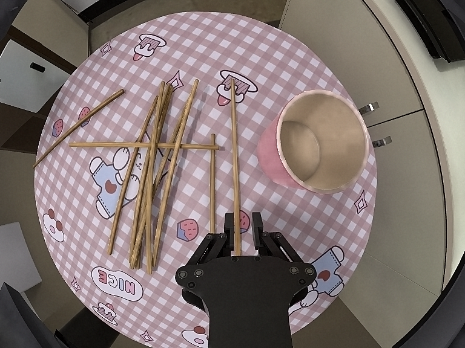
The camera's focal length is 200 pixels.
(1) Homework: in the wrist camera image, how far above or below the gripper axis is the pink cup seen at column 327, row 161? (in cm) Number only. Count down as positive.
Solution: -3.0
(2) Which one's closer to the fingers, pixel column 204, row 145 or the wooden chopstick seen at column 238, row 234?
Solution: wooden chopstick seen at column 238, row 234
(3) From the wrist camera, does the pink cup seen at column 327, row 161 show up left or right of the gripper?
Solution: right
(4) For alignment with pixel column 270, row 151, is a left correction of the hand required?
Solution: no
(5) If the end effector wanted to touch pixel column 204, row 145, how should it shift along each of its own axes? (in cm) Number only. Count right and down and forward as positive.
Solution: (-4.2, -3.9, +8.3)
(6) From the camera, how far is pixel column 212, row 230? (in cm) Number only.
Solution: 24.8
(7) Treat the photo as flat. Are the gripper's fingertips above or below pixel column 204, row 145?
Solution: below
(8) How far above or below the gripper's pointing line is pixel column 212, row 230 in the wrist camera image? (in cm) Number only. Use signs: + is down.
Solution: +5.8
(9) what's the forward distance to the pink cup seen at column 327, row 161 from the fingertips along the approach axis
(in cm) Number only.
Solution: 6.1
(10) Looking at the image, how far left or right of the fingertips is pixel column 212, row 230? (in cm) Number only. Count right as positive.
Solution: -3.5
